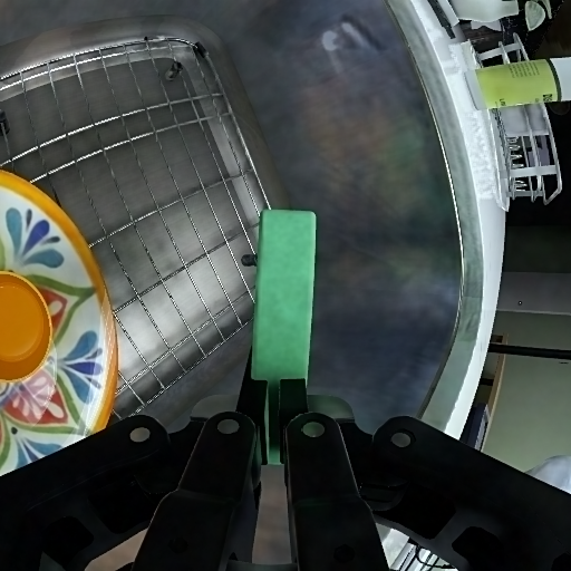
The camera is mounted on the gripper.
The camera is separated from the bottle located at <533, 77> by 20.0 cm.
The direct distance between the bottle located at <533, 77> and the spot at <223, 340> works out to 50.4 cm.
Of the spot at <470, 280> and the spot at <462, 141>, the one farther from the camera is the spot at <470, 280>.
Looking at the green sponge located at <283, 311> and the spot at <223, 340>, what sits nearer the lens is the green sponge located at <283, 311>.
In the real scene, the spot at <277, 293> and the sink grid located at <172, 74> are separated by 30.4 cm, point to point.
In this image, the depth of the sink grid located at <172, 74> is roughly 23.7 cm.
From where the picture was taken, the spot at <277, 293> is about 7.8 cm away.
